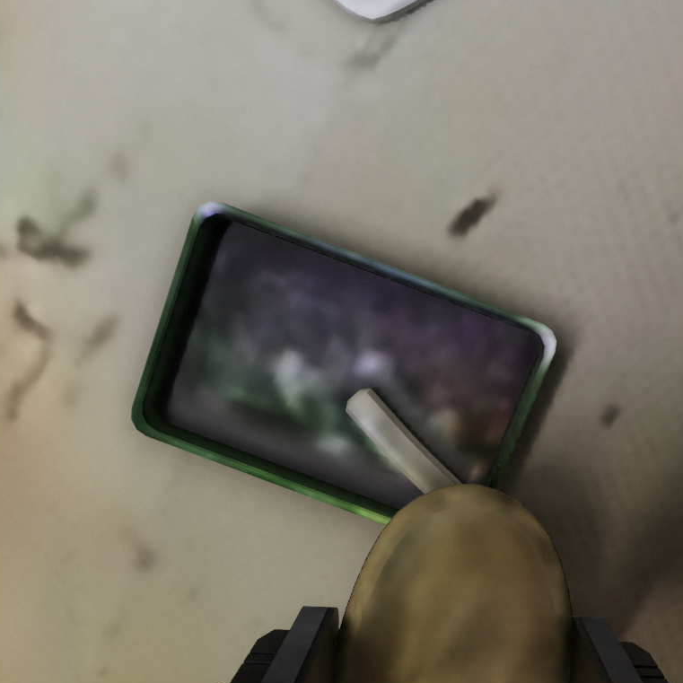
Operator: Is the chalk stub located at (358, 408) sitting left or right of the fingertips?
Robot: left
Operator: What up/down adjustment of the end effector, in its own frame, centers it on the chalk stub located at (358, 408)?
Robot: 4.8 cm up
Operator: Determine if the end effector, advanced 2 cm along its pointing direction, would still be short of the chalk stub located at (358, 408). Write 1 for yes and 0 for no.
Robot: 1
